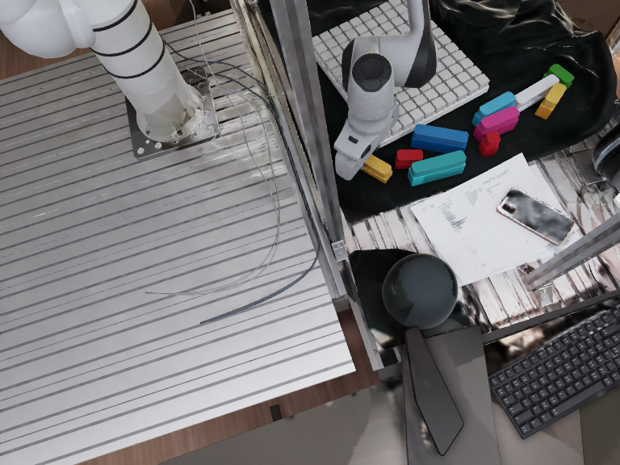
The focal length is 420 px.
The real-world distance between the printed paper at (460,208) and the keyboard at (546,387) is approximately forty centimetres.
The z-distance from the camera to the keyboard at (546,387) is eighty-two centimetres.
The dark angular slab at (434,416) sits seventy-nine centimetres from the camera.
The depth at the spot at pixel (42,383) is eighty-five centimetres.
In terms of distance to the camera, between the printed paper at (460,208) and the dark rounded dome at (395,291) the larger belongs to the printed paper.
In the comparison between the spot at pixel (421,50) and the spot at pixel (130,110), the closer to the camera is the spot at pixel (421,50).
Relative to the camera, the spot at pixel (102,339) sits at a depth of eighty-seven centimetres.
Of the spot at pixel (479,186) and the spot at pixel (394,15), the camera is closer to the spot at pixel (479,186).
